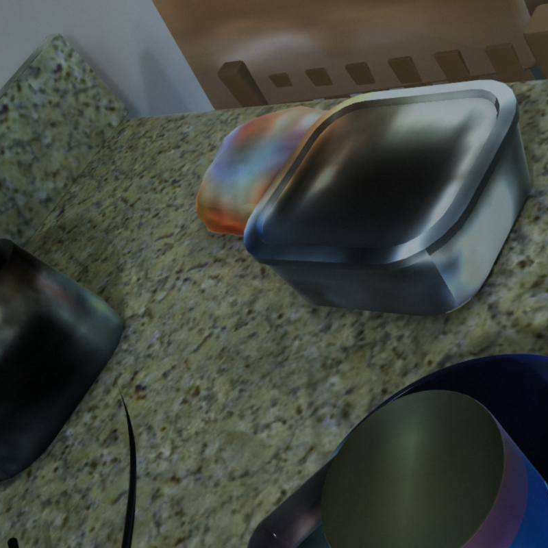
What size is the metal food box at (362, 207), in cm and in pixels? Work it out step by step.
Real size ≈ 17.8 cm
Edge pixels: (247, 221), (529, 189)
Apparent size = sqrt((529 - 247)^2 + (221 - 189)^2) = 284 px
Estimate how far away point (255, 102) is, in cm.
97.7
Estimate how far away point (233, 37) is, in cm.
93.9
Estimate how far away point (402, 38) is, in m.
0.82
